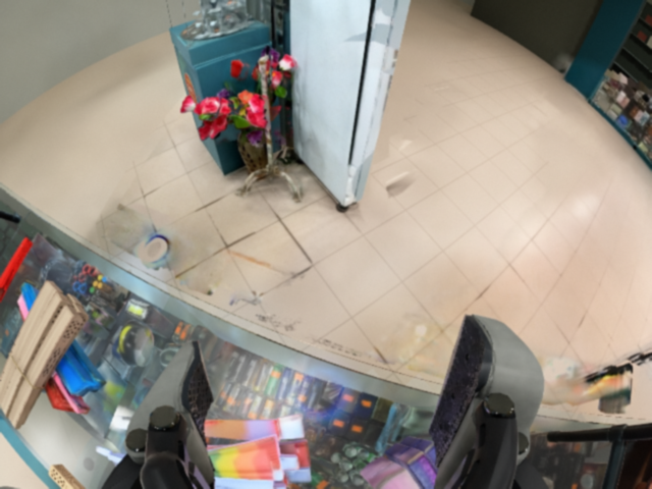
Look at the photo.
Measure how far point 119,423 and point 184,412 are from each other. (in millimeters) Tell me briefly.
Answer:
Straight line: 338 mm.
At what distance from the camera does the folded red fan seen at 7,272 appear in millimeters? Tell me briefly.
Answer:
Estimated at 329 mm.
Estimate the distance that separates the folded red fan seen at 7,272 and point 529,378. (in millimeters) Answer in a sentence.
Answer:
I'd say 691 mm.
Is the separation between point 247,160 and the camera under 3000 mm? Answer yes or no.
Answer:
Yes.
